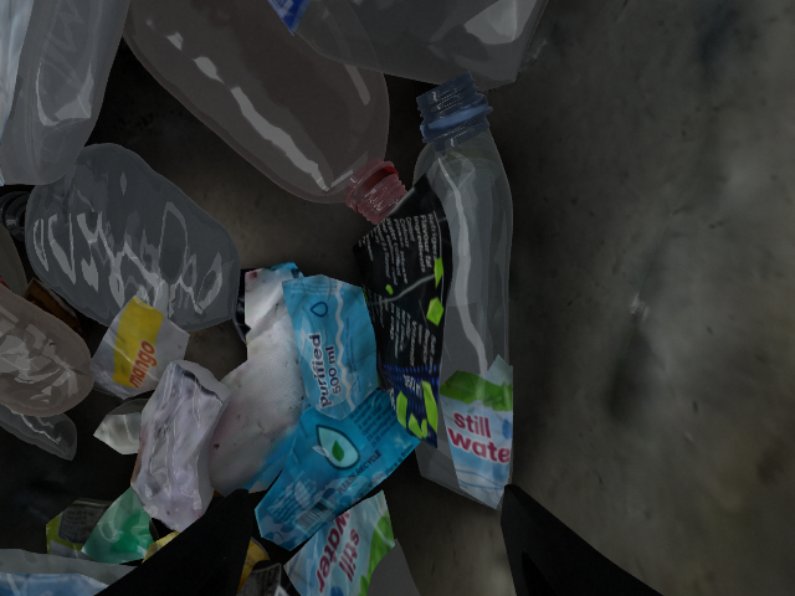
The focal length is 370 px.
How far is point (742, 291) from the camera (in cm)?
12.7
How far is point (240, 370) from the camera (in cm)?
21.3
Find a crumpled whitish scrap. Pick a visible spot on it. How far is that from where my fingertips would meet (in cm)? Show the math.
Where the fingertips would meet: at (378, 504), depth ≈ 9.9 cm
Crumpled whitish scrap: at (178, 446), depth ≈ 19.0 cm
Forward = object depth - fingertip depth = 19.0 - 9.9 = 9.1 cm
Right of the fingertips ≈ -10.8 cm
Down from the fingertips ≈ 2.1 cm
Total distance = √(forward² + right² + down²) = √(9.1² + (-10.8)² + 2.1²) = 14.3 cm
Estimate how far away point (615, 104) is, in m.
0.163
